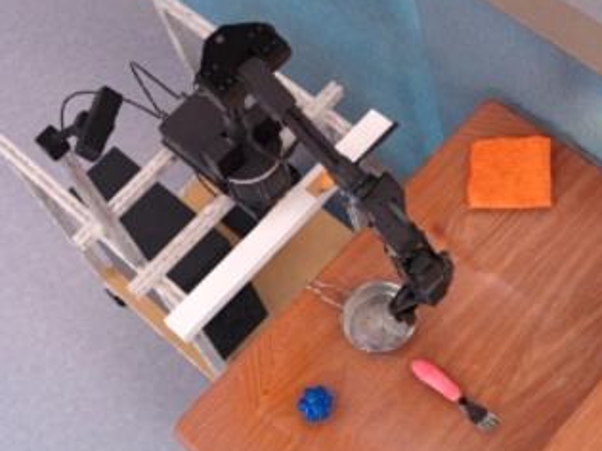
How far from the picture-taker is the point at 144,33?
2819 millimetres

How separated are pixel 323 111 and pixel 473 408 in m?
0.50

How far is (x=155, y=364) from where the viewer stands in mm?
2446

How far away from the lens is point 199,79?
1.45 meters

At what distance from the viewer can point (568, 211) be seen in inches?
67.73

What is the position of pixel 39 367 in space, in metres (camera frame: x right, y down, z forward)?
(-0.502, 0.273, 2.493)

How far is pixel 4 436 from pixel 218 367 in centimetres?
56.2

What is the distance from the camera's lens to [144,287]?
179.0 centimetres

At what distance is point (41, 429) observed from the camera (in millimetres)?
2433

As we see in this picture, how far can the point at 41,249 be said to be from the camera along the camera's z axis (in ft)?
8.58

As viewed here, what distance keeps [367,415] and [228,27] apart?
525 mm

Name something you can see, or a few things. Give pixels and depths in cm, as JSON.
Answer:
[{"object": "folded cloth", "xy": [520, 171], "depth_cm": 175.4}, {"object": "silver metal pan", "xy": [383, 337], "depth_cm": 169.0}, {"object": "fork", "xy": [434, 381], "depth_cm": 163.2}]

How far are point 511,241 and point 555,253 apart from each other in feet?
0.20

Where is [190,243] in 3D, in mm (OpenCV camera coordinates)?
(-155, 25, 1821)

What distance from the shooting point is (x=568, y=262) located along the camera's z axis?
5.534 feet
